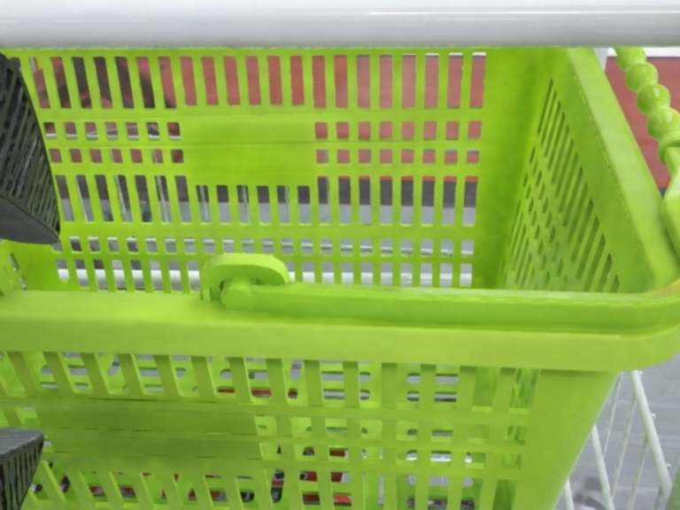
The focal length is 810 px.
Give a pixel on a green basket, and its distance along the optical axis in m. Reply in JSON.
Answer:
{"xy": [557, 191], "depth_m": 0.363}

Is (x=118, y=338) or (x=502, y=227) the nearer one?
(x=118, y=338)

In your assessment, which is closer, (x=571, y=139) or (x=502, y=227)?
(x=571, y=139)

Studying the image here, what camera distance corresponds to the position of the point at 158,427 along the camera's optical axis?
0.281 metres

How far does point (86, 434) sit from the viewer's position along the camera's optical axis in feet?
0.939

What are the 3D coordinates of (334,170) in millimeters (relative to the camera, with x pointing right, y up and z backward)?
(-3, 48, -460)

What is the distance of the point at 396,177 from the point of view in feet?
1.507

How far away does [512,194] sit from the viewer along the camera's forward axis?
451mm

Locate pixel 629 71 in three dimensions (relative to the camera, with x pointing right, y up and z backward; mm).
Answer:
(117, 74, -326)

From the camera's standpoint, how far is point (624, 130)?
12.12 inches

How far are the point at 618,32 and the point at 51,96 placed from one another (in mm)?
358

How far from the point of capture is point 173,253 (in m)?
0.495

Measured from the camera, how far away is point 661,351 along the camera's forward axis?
0.220 metres

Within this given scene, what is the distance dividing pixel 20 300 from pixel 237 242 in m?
0.253

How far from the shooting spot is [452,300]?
21.8 cm

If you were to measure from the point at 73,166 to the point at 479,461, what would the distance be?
280 mm

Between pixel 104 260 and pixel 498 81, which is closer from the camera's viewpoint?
pixel 498 81

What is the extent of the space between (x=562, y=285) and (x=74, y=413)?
0.639 ft
